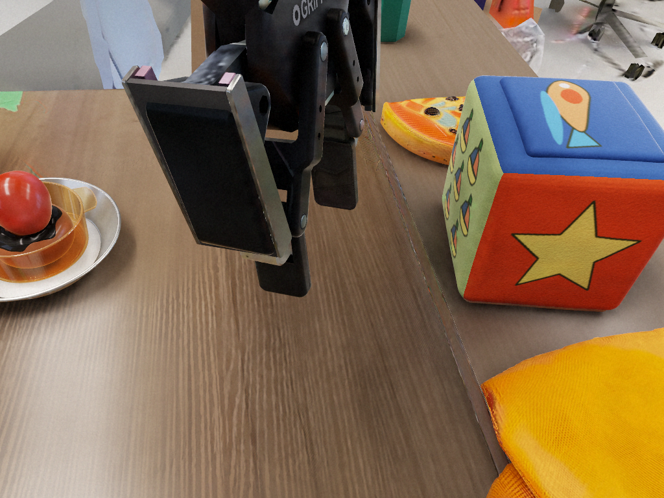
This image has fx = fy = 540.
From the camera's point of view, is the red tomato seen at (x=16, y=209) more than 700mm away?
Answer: nope
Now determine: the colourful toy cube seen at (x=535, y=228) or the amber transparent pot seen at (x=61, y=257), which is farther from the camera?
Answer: amber transparent pot
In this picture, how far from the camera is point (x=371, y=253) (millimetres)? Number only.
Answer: 464
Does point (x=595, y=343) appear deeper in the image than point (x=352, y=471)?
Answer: nope
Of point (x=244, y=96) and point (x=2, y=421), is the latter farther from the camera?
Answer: yep
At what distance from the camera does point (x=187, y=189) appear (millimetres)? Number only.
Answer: 164
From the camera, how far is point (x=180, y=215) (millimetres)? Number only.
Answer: 481
